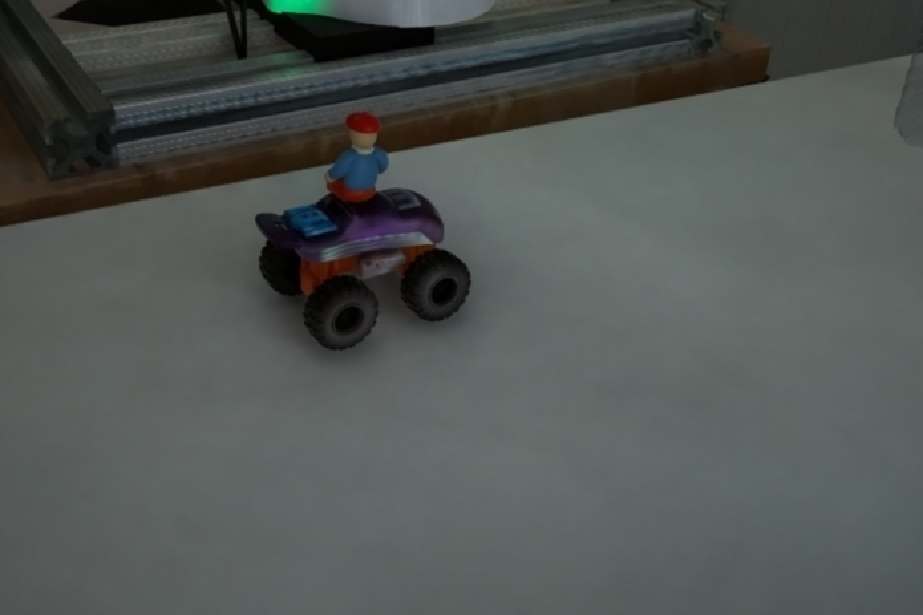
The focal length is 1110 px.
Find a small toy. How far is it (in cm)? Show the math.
Pixel: (363, 175)
Edges: (344, 200), (376, 117)
Span in pixels = √((376 - 344)² + (200 - 117)²) = 89 px
Real span ≈ 3.4 cm
Depth = focal length × real span / span in pixels = 1110 × 3.4 / 89 = 42.4 cm
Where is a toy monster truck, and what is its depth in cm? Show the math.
Pixel: (437, 276)
Edges: (275, 289), (443, 239)
Span in pixels = √((443 - 275)² + (289 - 239)²) = 175 px
Real span ≈ 6.8 cm
Depth = focal length × real span / span in pixels = 1110 × 6.8 / 175 = 43.1 cm
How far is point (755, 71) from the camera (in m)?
0.890
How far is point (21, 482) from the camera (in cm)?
33.8
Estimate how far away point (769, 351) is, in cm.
43.1
